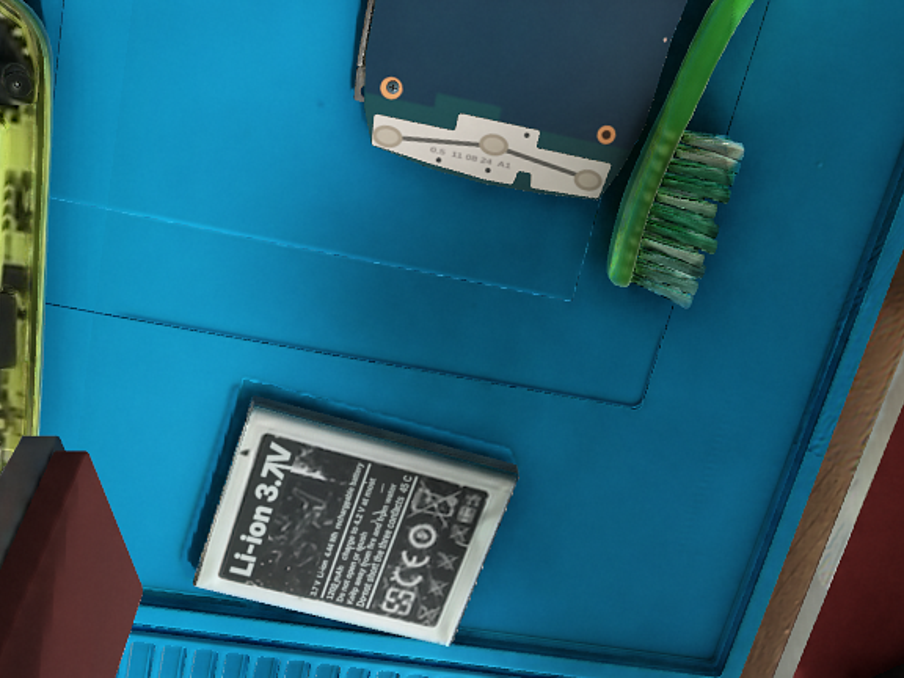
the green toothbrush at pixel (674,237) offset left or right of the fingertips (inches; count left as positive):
-0.9
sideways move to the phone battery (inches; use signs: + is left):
+1.8
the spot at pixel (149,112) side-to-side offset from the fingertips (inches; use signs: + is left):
+2.8
